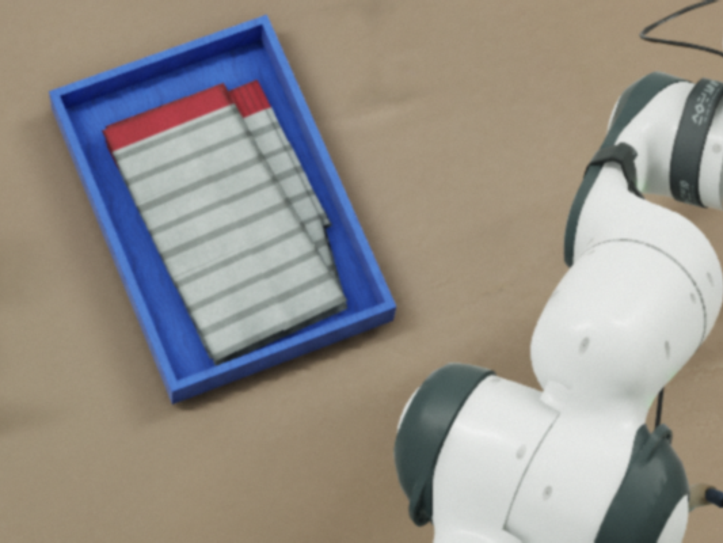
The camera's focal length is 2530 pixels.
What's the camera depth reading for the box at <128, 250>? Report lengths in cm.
236 centimeters
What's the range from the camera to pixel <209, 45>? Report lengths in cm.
240 centimeters
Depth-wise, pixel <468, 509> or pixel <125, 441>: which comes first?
pixel <468, 509>
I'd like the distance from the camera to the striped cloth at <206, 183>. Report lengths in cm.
237 centimeters
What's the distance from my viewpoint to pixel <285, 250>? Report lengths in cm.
235 centimeters
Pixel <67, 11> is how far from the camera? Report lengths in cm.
245 centimeters
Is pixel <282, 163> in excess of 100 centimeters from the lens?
yes
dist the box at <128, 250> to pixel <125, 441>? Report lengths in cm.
18 centimeters
